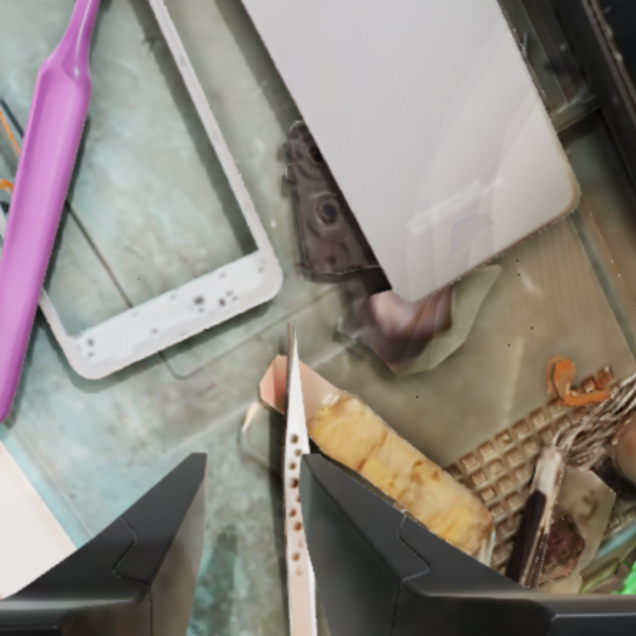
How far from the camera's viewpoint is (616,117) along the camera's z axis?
0.159 metres

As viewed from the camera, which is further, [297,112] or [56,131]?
[297,112]

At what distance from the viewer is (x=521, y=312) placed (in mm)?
168

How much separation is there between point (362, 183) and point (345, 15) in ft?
0.166

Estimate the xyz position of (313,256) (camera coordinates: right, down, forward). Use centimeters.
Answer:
(-0.3, -2.0, 14.6)

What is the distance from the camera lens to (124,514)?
0.212 feet

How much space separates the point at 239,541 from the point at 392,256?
0.113 meters

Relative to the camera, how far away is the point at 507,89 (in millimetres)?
157

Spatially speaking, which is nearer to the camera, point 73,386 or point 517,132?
point 73,386

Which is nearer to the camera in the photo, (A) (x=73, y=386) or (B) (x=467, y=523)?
(A) (x=73, y=386)

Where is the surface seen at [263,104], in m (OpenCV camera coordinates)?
(-0.019, -0.069, 0.147)

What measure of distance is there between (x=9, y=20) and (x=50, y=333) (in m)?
0.097

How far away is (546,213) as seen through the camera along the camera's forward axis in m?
0.160

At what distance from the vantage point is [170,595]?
5.9 centimetres

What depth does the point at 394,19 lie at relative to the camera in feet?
0.487

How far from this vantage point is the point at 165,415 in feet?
0.457

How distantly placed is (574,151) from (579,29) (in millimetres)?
36
